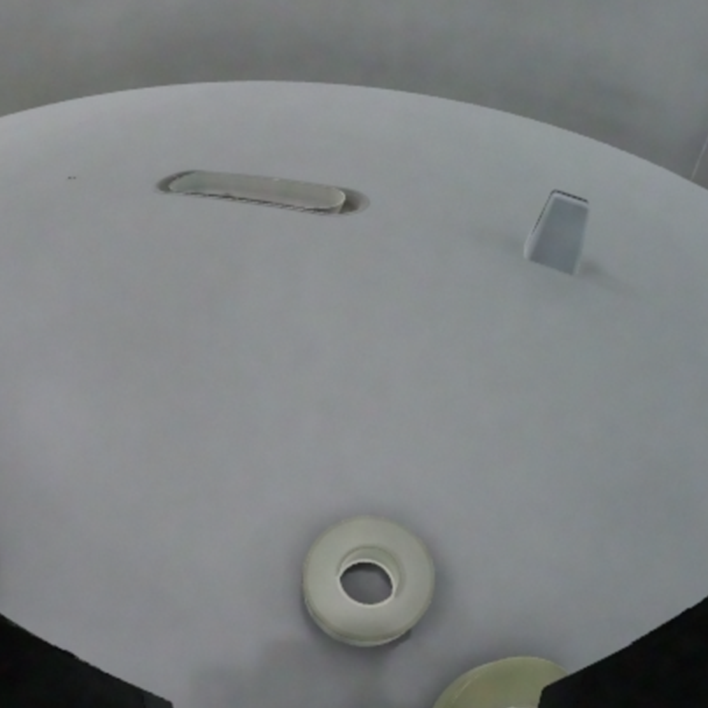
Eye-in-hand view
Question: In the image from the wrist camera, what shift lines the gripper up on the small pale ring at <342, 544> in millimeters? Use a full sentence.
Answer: Pointing the fingers straight at the small pale ring at <342, 544> calls for a shift of 1 millimetre left and 17 millimetres up.

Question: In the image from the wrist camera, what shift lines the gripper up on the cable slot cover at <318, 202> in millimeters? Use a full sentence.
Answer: Pointing the fingers straight at the cable slot cover at <318, 202> calls for a shift of 11 millimetres left and 277 millimetres up.

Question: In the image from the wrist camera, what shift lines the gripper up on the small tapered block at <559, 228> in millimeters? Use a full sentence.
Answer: Pointing the fingers straight at the small tapered block at <559, 228> calls for a shift of 172 millimetres right and 208 millimetres up.

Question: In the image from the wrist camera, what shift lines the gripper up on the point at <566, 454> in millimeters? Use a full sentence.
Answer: Pointing the fingers straight at the point at <566, 454> calls for a shift of 115 millimetres right and 45 millimetres up.

